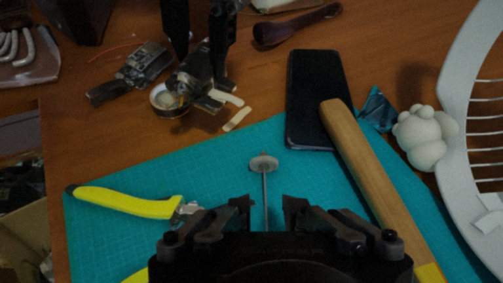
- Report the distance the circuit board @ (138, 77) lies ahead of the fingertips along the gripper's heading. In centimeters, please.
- 16.9 cm
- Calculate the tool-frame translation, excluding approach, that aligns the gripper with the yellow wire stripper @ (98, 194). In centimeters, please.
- left by 14.1 cm, then down by 1.2 cm
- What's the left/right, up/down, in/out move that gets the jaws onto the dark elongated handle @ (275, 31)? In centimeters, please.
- right by 2.1 cm, then up by 15.4 cm, then forward by 19.6 cm
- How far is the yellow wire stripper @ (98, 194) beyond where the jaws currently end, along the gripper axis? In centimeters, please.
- 5.3 cm
